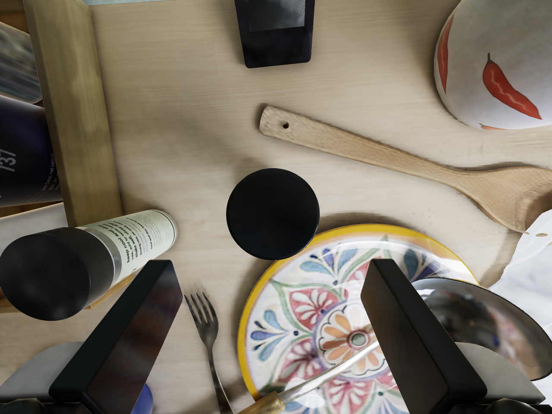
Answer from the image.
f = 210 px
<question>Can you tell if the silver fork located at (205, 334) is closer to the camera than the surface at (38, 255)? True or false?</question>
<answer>False.</answer>
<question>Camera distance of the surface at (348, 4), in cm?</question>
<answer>Its depth is about 18.8 centimetres.</answer>
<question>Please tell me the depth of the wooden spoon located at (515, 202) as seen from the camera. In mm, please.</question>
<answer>The wooden spoon located at (515, 202) sits about 208 millimetres away.</answer>
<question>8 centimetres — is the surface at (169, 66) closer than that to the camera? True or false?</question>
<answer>False.</answer>
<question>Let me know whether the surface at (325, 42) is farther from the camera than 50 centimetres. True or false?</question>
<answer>False.</answer>
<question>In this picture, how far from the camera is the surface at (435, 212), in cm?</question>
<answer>That's 21.6 centimetres.</answer>
